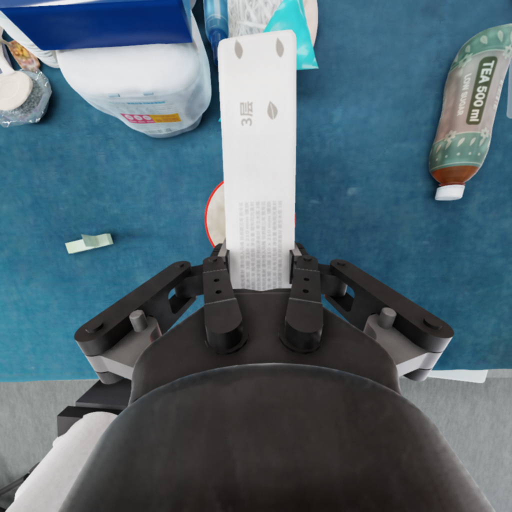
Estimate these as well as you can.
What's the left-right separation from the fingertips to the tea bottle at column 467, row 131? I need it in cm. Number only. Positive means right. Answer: 30.3
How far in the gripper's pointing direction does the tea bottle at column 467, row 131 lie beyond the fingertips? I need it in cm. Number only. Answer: 18.3
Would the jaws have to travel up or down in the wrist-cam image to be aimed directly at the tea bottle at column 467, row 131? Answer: up
